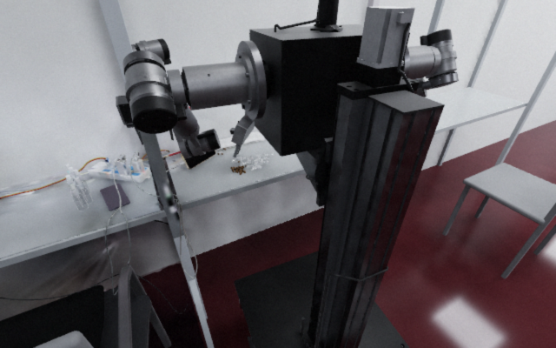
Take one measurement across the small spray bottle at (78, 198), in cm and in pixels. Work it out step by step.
Real size: about 10.5 cm
Opposite edges: (71, 183), (84, 210)
Size in pixels = sqrt((84 - 71)^2 + (210 - 183)^2) = 30 px
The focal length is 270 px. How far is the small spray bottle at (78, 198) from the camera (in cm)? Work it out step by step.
Distance = focal length * real size / size in pixels = 270 * 10.5 / 30 = 94.5 cm
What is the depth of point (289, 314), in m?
1.036
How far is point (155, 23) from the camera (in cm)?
99.0
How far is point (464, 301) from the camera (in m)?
1.425
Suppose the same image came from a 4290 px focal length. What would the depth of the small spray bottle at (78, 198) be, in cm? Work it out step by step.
Distance = focal length * real size / size in pixels = 4290 * 10.5 / 30 = 1501.5 cm
